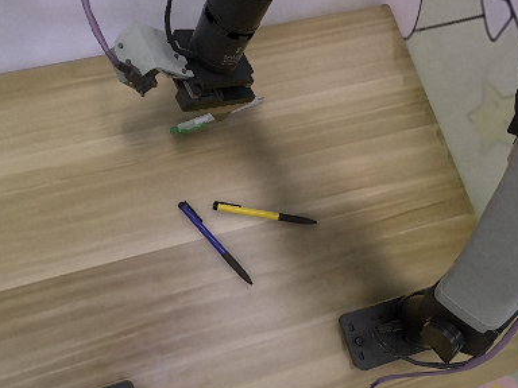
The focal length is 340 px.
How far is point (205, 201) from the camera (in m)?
0.477
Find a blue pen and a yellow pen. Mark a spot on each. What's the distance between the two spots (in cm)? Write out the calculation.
Blue pen: at (209, 235), depth ≈ 45.5 cm
Yellow pen: at (292, 217), depth ≈ 47.0 cm
Difference across the image ≈ 11.4 cm
Depth difference = 47.0 - 45.5 = 1.5 cm
Total distance = sqrt(difference across the image^2 + depth difference^2) = sqrt(11.4^2 + 1.5^2) = 11.5 cm
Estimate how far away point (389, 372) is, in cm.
43.9
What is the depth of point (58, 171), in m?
0.471
